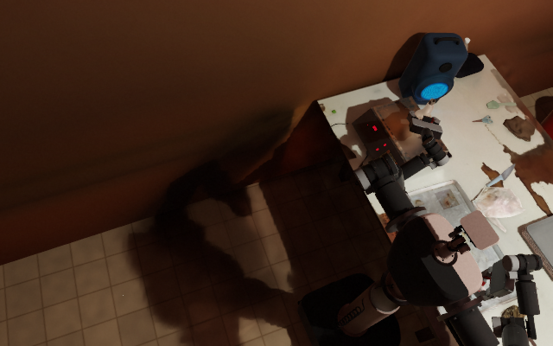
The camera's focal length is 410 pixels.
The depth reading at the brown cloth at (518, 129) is 242 centimeters.
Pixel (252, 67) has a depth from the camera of 201 centimeters.
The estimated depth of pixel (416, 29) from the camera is 228 centimeters.
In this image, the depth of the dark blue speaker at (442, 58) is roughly 214 centimeters.
